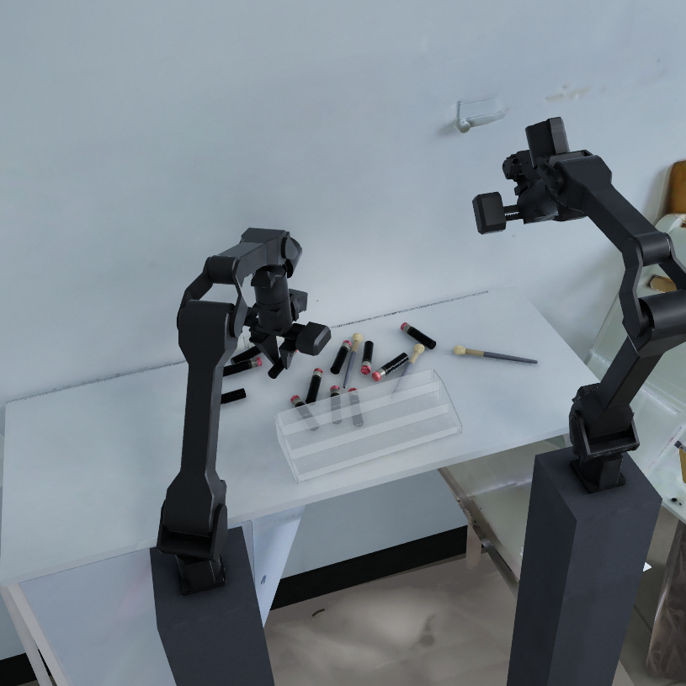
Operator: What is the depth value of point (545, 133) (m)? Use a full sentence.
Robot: The depth of point (545, 133) is 1.20 m.
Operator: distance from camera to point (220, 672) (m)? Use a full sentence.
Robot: In camera coordinates, point (220, 672) has a depth of 1.21 m.
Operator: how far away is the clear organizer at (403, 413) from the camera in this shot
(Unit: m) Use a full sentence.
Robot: From the lens, the clear organizer at (403, 413) is about 1.39 m away.
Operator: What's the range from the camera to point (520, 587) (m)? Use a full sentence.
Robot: The distance between the lens and point (520, 587) is 1.54 m.
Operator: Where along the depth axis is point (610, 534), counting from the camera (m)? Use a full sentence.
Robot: Point (610, 534) has a depth from the camera of 1.27 m.
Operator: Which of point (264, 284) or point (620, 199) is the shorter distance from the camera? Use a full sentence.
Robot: Of point (264, 284) and point (620, 199), the camera is closer to point (620, 199).
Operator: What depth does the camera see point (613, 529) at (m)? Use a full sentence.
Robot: Point (613, 529) sits 1.26 m from the camera.
